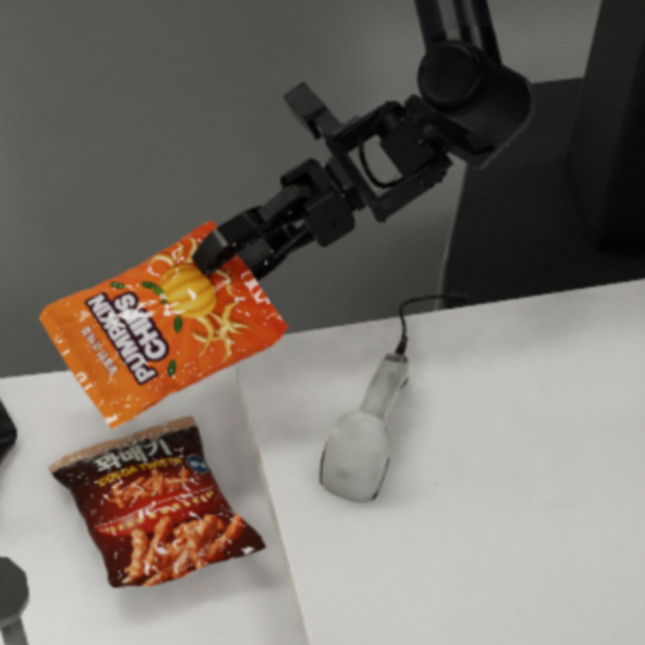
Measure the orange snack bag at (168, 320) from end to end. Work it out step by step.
Physical size ≈ 21.3 cm
Edge pixels: (72, 371), (252, 277)
Size in pixels = sqrt((252 - 72)^2 + (371 - 277)^2) = 203 px
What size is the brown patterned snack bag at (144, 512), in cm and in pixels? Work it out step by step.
Physical size ≈ 14.4 cm
Edge pixels: (93, 540), (212, 476)
Size in pixels = sqrt((212 - 93)^2 + (540 - 476)^2) = 135 px
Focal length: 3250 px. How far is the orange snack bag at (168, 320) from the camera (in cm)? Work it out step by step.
Depth = focal length * physical size / size in pixels = 3250 * 21.3 / 203 = 341.0 cm
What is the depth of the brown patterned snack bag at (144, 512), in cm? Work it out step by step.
Depth = focal length * physical size / size in pixels = 3250 * 14.4 / 135 = 346.7 cm
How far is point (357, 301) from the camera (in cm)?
448.3
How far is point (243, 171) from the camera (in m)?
4.62
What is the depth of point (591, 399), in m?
3.47
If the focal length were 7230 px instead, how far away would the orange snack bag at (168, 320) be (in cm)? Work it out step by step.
Depth = focal length * physical size / size in pixels = 7230 * 21.3 / 203 = 758.6 cm
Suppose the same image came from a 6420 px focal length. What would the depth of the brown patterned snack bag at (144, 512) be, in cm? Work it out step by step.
Depth = focal length * physical size / size in pixels = 6420 * 14.4 / 135 = 684.8 cm
